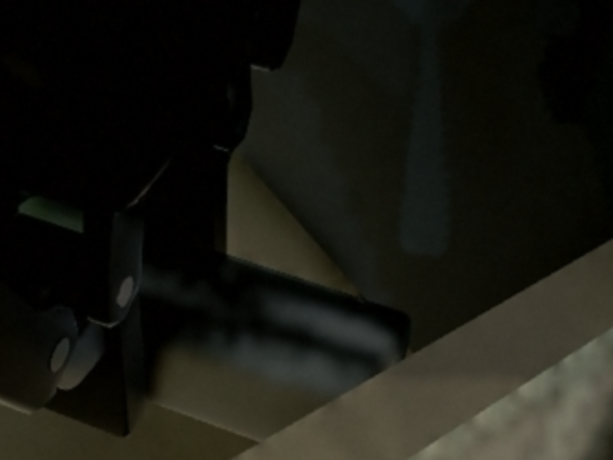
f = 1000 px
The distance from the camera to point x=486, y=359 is 14.2 centimetres.
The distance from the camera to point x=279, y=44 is 19.0 centimetres.
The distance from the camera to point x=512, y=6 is 18.1 centimetres.
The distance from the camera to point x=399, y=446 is 13.2 centimetres.
